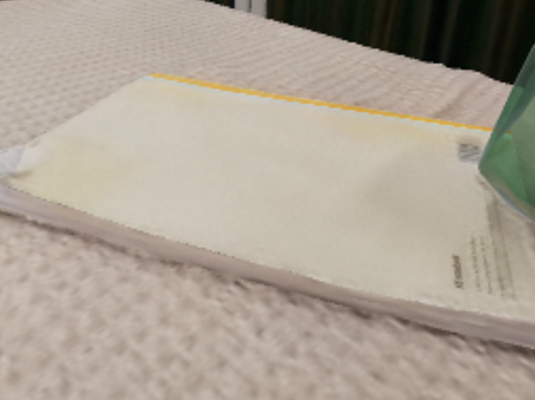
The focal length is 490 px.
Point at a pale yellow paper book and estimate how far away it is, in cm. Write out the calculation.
Position in the image: (206, 183)
Edge pixels: (36, 137), (534, 242)
Size in pixels = sqrt((534 - 36)^2 + (242 - 137)^2) = 509 px
True size ≈ 21.0 cm
Distance from the camera = focal length * true size / size in pixels = 490 * 21.0 / 509 = 20.2 cm
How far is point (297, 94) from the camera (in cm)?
31.5
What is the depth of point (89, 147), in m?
0.219
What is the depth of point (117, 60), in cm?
35.2
